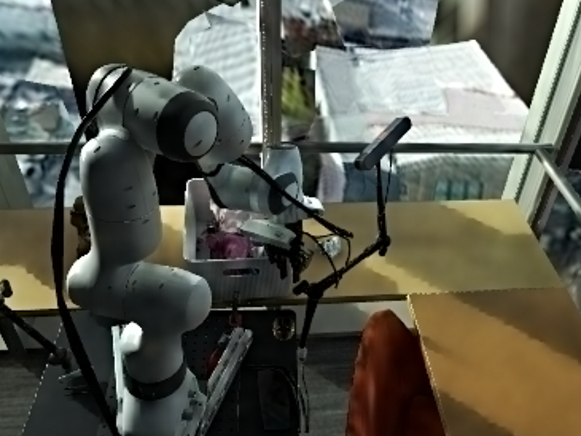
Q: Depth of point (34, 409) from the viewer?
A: It's about 1.35 meters away.
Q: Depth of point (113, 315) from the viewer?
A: It's about 1.05 meters away.
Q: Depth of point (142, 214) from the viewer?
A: It's about 0.93 meters away.
